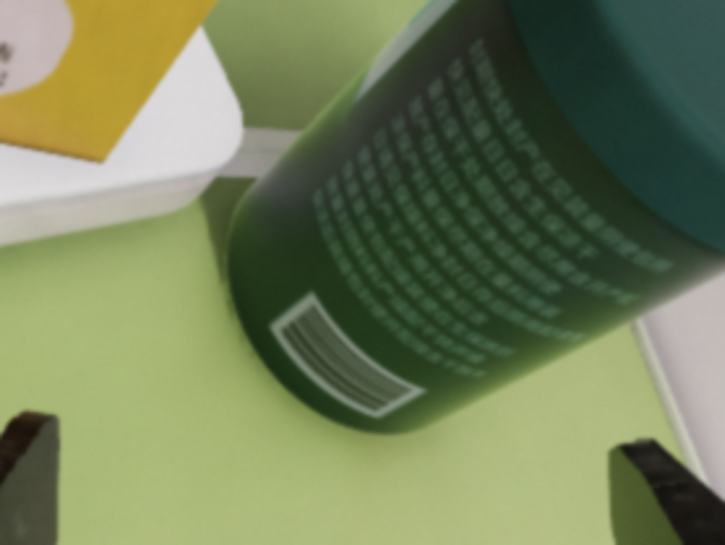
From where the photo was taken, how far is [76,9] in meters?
0.195

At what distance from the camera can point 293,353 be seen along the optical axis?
276 millimetres

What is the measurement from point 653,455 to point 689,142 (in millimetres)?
118

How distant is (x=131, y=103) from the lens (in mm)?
226

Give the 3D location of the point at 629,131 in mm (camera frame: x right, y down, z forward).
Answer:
(52, -28, 185)

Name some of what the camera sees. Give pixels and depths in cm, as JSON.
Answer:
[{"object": "green canister", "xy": [676, 79], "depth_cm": 18.3}, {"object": "green tin", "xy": [374, 262], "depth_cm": 24.2}]

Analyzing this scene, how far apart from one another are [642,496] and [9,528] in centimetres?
4.8

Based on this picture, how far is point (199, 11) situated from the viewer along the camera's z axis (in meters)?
0.201

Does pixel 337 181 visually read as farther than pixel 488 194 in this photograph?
Yes

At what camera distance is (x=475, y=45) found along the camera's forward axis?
0.207 m

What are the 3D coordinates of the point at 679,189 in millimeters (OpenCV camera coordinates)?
(63, -17, 188)

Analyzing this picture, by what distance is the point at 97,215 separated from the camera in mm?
261

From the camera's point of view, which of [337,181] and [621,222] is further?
[337,181]

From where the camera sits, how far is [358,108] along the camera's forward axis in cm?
24.5

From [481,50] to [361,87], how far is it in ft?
0.169

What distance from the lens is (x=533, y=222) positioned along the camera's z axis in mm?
209

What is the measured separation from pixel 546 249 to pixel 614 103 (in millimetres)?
41
